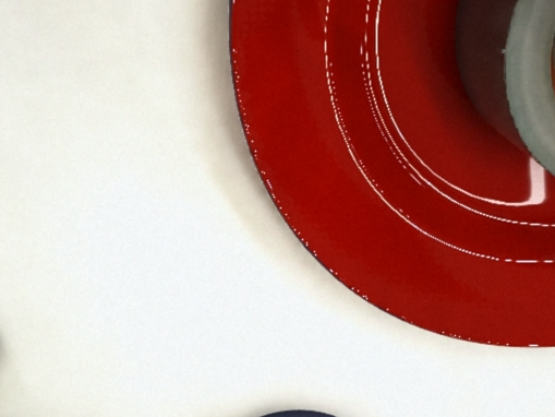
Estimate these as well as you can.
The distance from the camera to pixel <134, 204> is 25 centimetres.
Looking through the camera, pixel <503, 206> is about 27 centimetres away.
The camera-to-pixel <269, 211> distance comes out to 26 centimetres.
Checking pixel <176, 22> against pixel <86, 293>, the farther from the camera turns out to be pixel <86, 293>.
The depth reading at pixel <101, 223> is 26 centimetres.
